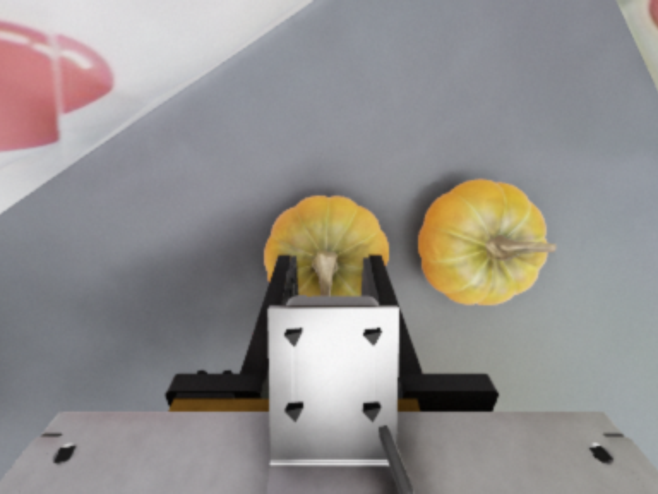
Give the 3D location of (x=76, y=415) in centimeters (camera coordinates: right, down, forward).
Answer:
(-6.4, 4.3, 8.1)

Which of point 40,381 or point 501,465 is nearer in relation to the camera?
point 501,465

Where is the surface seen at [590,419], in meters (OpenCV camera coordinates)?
(0.065, 0.043, 0.081)

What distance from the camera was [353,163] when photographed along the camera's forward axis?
235 millimetres

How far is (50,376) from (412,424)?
0.304 m

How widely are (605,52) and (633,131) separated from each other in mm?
59

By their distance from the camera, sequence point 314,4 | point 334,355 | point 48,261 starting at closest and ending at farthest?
point 334,355, point 314,4, point 48,261

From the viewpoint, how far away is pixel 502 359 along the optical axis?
254mm

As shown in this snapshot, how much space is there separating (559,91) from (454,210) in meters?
0.130

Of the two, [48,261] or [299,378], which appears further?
[48,261]

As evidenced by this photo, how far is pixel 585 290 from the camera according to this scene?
24.8cm

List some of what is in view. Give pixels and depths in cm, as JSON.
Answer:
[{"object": "orange pumpkin", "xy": [473, 232], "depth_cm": 19.0}]

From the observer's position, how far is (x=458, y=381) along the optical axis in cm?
9.4

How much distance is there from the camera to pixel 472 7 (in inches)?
8.78

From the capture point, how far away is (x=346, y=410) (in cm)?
6.8

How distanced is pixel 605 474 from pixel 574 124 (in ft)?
0.798

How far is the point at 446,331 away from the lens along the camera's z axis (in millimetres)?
251

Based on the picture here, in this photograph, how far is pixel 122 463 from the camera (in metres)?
0.071
